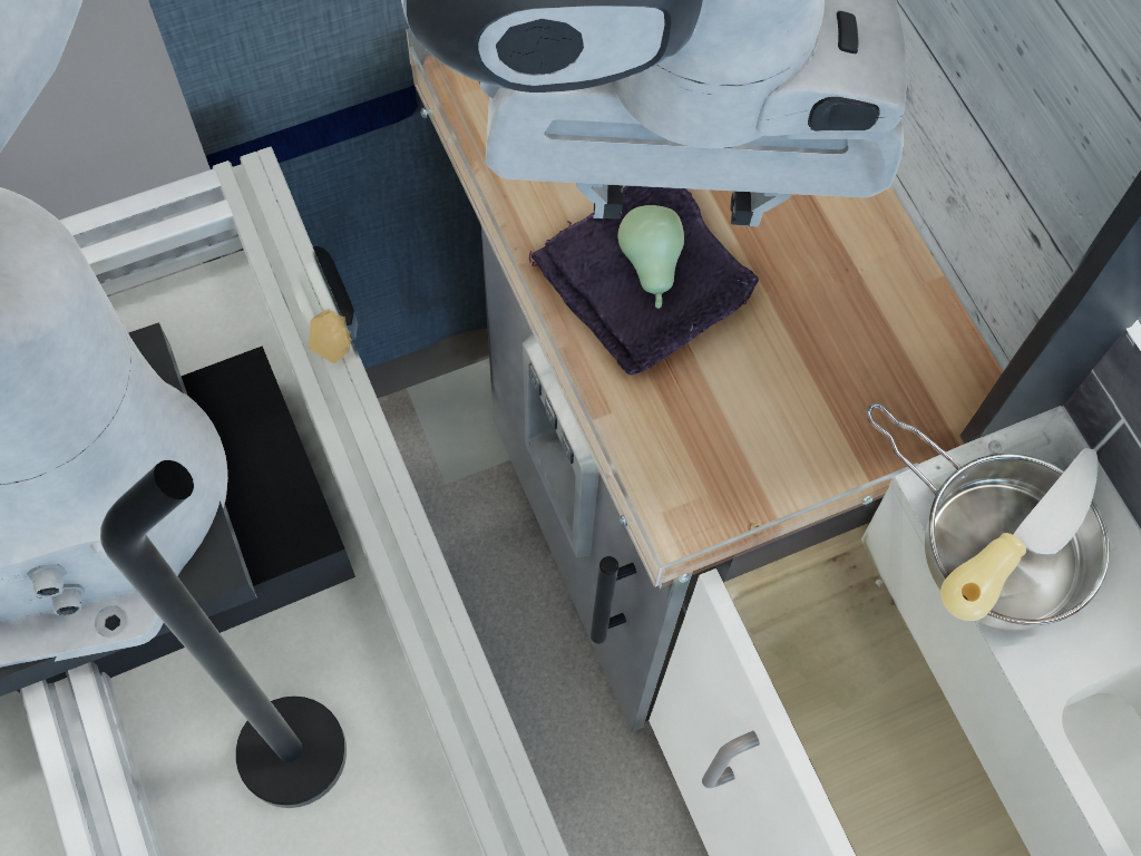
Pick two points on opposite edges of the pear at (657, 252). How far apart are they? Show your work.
True span: about 3.3 cm
Edge pixels: (634, 265), (683, 238)
Span in pixels = sqrt((683 - 634)^2 + (265 - 238)^2) = 56 px
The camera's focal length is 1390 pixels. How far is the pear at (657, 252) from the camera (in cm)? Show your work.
Distance = focal length * true span / span in pixels = 1390 * 3.3 / 56 = 81.9 cm
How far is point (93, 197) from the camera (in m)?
1.47
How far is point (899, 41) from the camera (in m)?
0.61
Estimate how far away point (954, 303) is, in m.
0.85
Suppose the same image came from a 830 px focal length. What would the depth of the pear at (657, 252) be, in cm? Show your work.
Distance = focal length * true span / span in pixels = 830 * 3.3 / 56 = 48.9 cm
